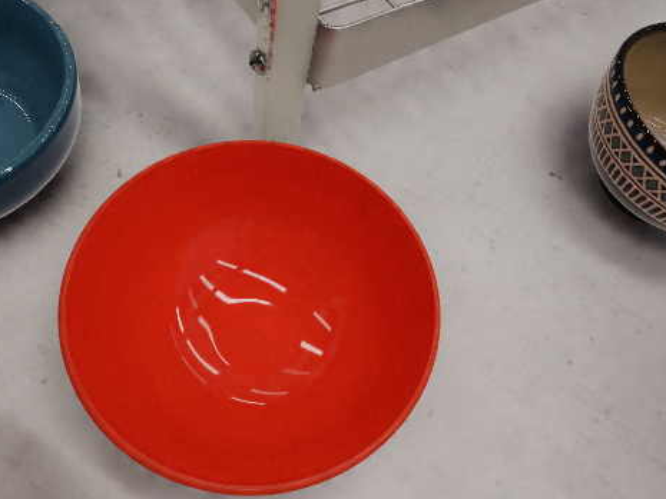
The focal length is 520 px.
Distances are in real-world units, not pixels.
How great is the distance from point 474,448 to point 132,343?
0.443ft

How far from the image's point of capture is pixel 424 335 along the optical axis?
0.537ft

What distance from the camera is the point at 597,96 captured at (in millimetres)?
245

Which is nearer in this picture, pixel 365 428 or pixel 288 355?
pixel 365 428

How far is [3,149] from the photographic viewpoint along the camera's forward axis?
22.0 cm

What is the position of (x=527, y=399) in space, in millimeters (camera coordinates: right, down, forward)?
(82, 63, 217)

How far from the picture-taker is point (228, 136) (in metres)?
0.252

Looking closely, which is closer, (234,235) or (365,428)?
(365,428)

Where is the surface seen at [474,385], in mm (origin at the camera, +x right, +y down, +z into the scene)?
(59, 57, 216)

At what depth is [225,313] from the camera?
0.199 meters

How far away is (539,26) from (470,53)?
0.204 ft

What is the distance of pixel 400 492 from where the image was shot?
192 millimetres

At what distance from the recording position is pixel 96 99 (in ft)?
0.814

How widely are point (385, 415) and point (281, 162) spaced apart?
0.308 feet

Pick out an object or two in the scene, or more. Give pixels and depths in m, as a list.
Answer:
- silver dish rack [281,37]: 0.177 m
- red bowl [229,260]: 0.204 m

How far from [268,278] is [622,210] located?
0.631 ft

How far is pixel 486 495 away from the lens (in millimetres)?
197
